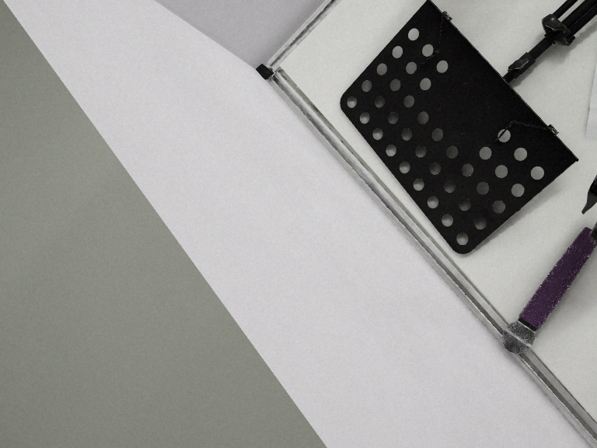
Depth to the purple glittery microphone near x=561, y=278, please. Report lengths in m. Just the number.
1.27

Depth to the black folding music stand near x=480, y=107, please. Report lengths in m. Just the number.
1.35

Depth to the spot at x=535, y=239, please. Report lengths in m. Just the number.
1.33

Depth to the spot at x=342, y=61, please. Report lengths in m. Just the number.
1.53

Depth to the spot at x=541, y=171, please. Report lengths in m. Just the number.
1.34

